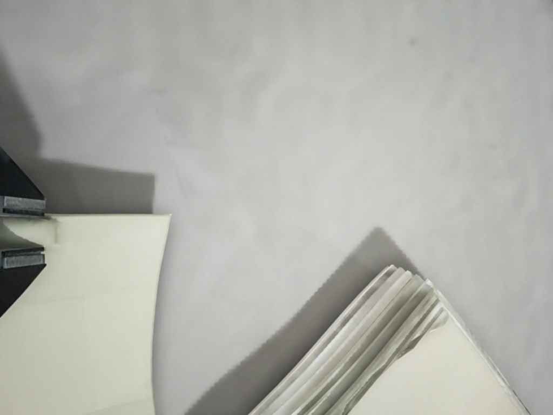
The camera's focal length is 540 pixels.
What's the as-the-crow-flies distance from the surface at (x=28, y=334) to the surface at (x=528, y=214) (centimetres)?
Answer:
23.1 cm
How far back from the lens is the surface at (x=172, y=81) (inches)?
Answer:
8.3 in
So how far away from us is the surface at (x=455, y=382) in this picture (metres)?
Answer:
0.203 m
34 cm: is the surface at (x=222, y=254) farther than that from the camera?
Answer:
no
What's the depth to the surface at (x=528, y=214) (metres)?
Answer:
0.270 m
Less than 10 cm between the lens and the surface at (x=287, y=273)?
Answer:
no
